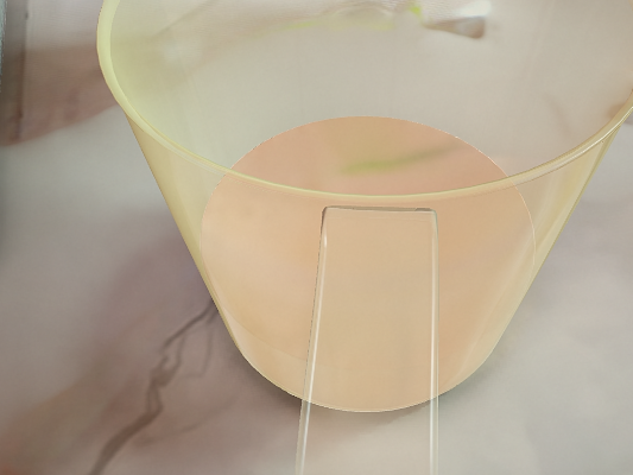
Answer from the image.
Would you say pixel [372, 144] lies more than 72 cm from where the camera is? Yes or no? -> No.
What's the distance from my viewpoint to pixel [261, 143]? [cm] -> 29.7 cm.
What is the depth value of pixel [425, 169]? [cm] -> 28.5 cm.
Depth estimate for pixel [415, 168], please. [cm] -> 28.6 cm.
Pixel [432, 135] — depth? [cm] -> 29.7 cm.
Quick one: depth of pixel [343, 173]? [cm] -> 28.5 cm.
